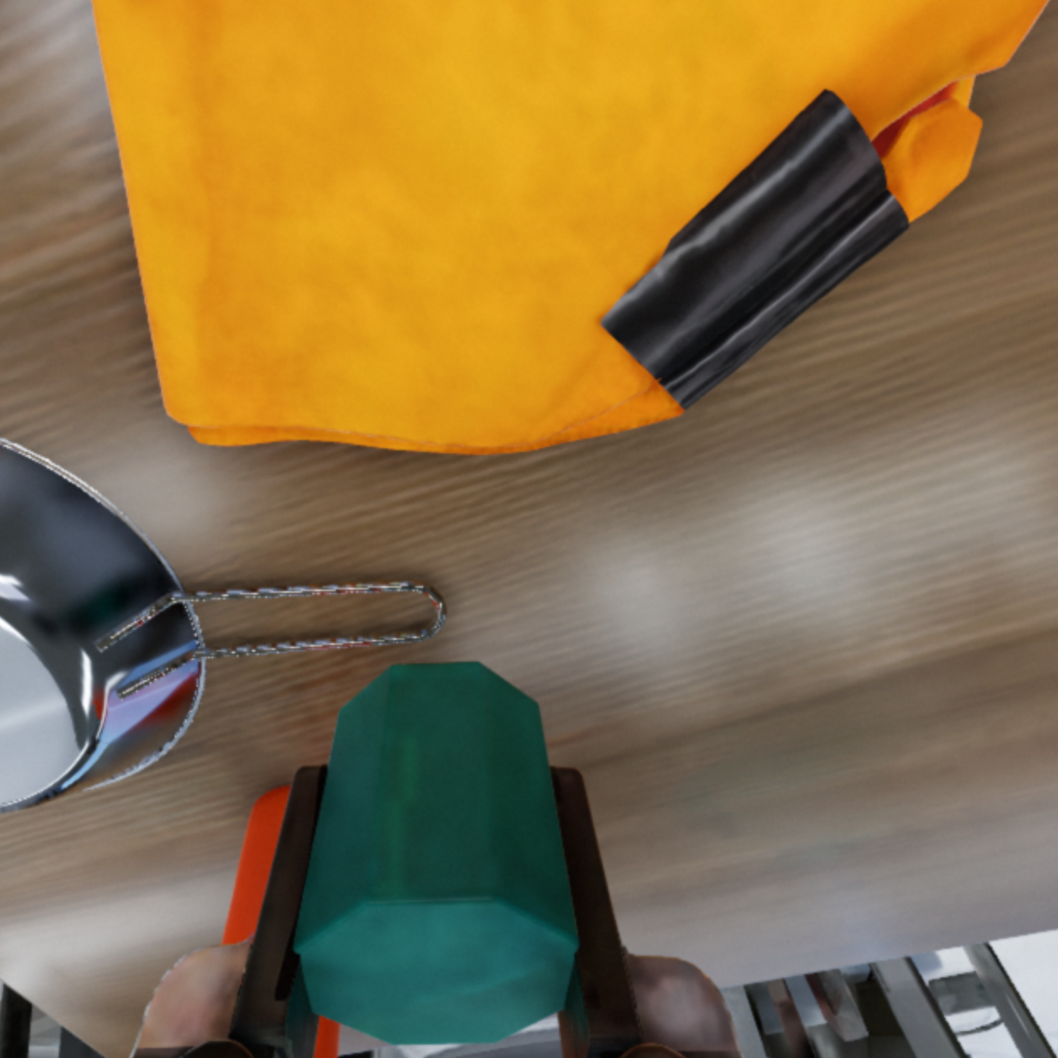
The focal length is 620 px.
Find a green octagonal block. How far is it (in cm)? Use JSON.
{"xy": [410, 916], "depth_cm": 7.6}
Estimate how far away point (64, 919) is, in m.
0.239
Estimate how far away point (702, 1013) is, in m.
0.077
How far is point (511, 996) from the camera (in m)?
0.085
